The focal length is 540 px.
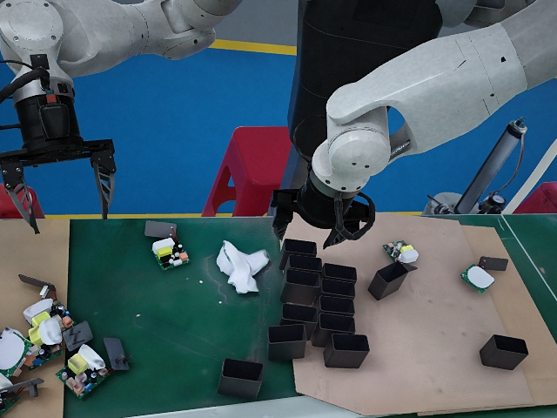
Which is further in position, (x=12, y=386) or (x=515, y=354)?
(x=515, y=354)

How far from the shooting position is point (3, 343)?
27.70 inches

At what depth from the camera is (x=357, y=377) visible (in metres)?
0.801

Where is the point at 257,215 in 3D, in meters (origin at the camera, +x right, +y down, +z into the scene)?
(-0.062, 0.019, 1.588)

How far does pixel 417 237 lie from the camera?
1042mm

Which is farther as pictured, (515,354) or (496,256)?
(496,256)

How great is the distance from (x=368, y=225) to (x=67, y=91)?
1.446ft

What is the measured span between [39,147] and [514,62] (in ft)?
1.861

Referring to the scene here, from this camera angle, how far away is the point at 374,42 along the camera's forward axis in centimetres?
79.8

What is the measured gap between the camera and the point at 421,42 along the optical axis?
0.803 meters

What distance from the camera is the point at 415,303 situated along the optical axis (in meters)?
0.924

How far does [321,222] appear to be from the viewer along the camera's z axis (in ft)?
2.486

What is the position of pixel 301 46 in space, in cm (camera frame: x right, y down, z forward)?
(3.6, -25.3, 84.6)

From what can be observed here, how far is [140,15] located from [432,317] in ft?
2.261

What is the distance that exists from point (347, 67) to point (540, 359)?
578mm

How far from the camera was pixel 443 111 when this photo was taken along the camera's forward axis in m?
0.596

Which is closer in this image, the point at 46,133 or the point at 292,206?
the point at 46,133
